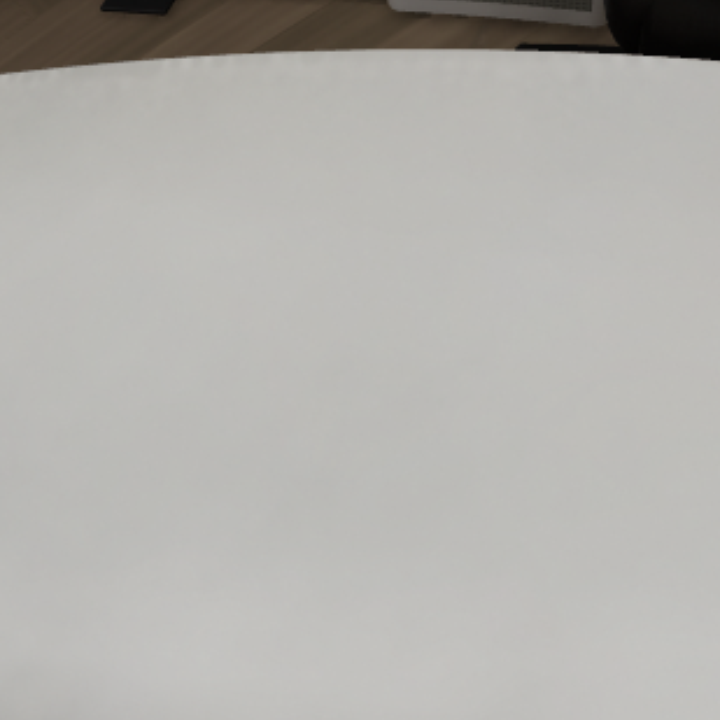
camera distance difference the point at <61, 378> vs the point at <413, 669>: 6.3 centimeters.
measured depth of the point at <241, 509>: 28.7 centimeters.
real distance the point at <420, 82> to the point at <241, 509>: 17.9 centimeters.
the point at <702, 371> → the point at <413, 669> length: 13.3 centimeters.
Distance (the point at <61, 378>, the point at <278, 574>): 11.3 centimeters.
